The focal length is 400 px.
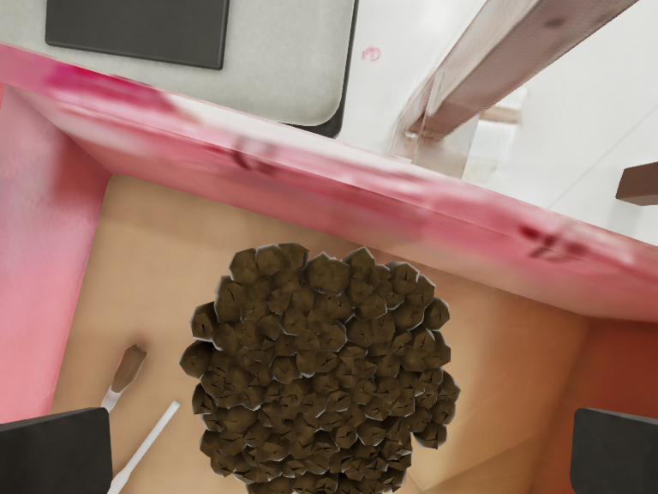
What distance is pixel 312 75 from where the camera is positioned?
45.4cm

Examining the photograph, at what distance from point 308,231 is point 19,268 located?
0.270 feet

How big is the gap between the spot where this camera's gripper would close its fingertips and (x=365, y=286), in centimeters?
2.9

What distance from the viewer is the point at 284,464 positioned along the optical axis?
85 millimetres

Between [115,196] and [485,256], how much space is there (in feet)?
0.389

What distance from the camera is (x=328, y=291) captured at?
81 millimetres

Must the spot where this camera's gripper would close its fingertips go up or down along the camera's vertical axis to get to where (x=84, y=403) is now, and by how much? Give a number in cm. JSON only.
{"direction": "down", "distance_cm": 2.1}

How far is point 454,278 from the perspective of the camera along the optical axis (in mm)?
139

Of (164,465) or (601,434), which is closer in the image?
(601,434)

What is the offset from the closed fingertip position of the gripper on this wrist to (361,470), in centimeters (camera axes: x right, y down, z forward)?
(0.5, 1.4, 1.7)

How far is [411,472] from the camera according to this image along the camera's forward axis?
0.154 meters

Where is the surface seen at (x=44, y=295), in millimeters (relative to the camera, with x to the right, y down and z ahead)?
(-86, 15, 120)

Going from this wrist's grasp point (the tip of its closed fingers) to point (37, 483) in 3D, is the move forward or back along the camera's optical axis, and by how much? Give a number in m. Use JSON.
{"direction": "back", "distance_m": 0.018}

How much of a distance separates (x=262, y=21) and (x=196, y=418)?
438 mm

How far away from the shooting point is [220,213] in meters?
0.134

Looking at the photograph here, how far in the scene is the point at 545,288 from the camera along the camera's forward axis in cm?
12.5

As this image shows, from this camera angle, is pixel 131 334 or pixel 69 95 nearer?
pixel 69 95

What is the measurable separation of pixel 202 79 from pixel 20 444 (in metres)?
0.474

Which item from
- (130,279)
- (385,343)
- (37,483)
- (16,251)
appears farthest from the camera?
(130,279)

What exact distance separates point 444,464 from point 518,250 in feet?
0.308

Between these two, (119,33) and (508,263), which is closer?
(508,263)

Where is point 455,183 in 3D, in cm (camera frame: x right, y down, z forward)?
(2.9, -1.5, 9.2)

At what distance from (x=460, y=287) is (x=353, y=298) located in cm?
7.1

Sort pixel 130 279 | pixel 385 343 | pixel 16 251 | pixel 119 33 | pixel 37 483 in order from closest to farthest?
pixel 37 483 < pixel 385 343 < pixel 16 251 < pixel 130 279 < pixel 119 33

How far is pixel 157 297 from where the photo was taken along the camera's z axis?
0.137m

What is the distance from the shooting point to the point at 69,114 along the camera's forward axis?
95mm

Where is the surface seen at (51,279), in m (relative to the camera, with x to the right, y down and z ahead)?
(-0.084, 0.010, 0.120)
